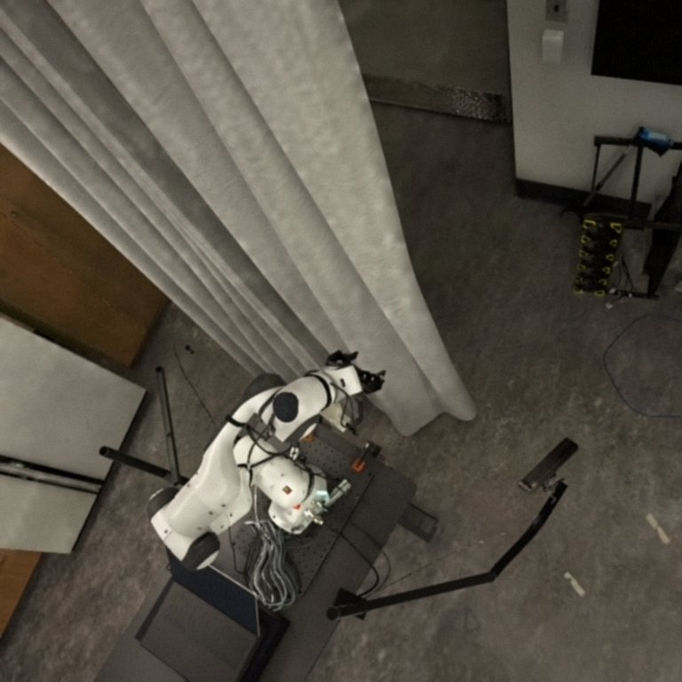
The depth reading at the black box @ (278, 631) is 2.04 metres.
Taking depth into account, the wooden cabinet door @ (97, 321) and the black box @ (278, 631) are 1.72 metres apart.
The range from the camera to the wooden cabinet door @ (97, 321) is 3.10 metres.
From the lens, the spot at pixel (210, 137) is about 1.28 metres away.
